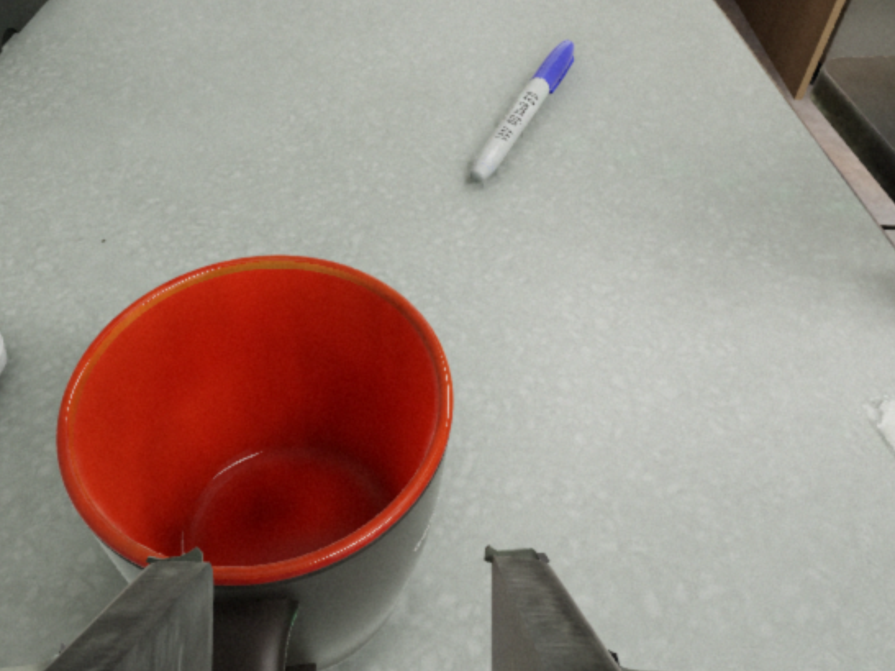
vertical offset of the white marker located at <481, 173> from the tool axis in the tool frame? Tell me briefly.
Go 11.0 cm up.
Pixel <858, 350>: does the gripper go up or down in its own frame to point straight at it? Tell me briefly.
Shift up.
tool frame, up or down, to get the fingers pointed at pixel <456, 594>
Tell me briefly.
It's down in the gripper's frame.
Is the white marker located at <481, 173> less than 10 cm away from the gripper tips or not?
No
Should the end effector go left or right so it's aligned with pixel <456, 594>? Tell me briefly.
Right, that's it.
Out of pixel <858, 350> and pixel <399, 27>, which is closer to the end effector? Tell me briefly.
Pretty sure it's pixel <858, 350>.
